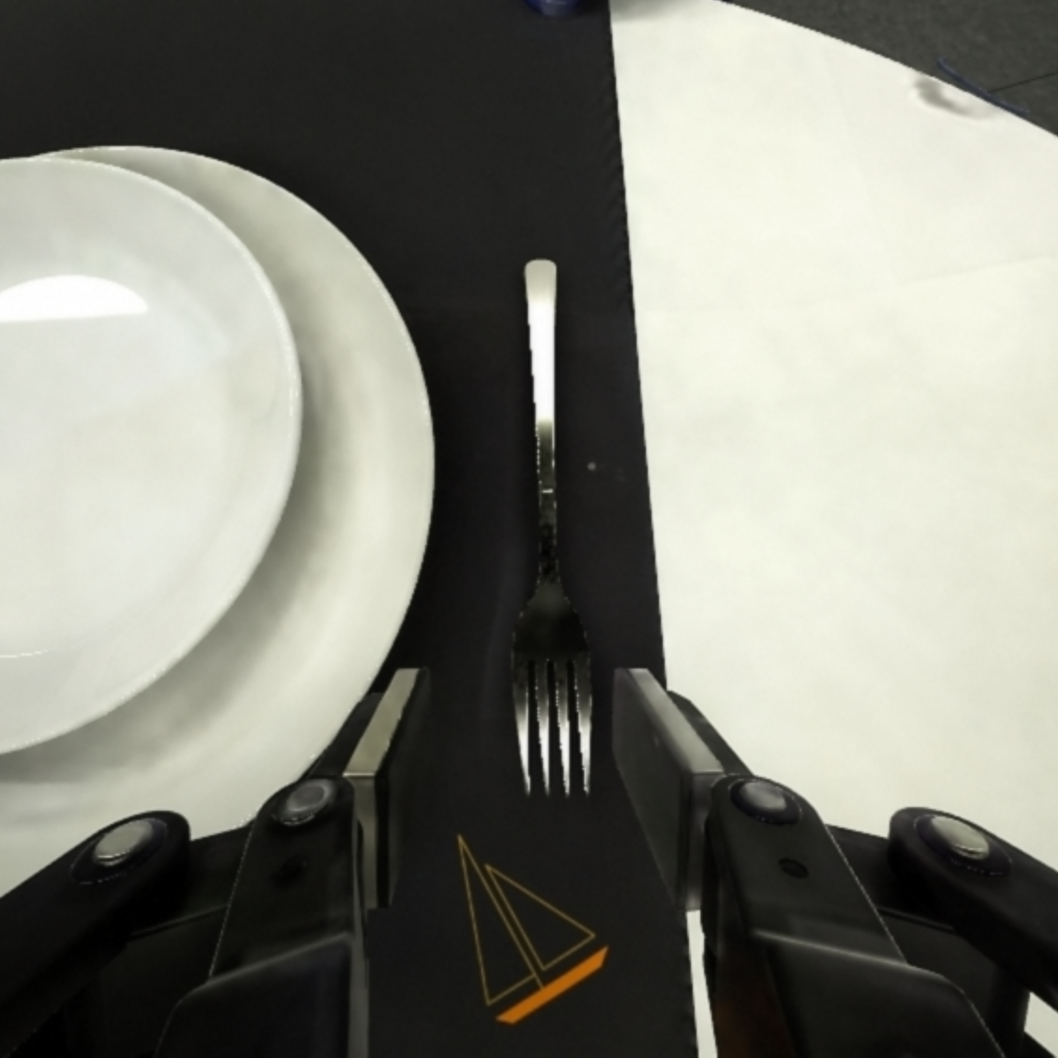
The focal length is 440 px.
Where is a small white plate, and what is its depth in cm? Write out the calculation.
Position in the image: (90, 452)
Opposite edges: (43, 157), (43, 741)
Span in pixels = 741 - 157 = 584 px
True span: about 18.7 cm
Depth = focal length * true span / span in pixels = 440 * 18.7 / 584 = 14.1 cm
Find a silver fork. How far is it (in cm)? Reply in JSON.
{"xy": [555, 617], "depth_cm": 14.9}
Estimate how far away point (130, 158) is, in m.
0.156
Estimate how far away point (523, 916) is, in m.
0.140
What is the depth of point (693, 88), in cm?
18.3
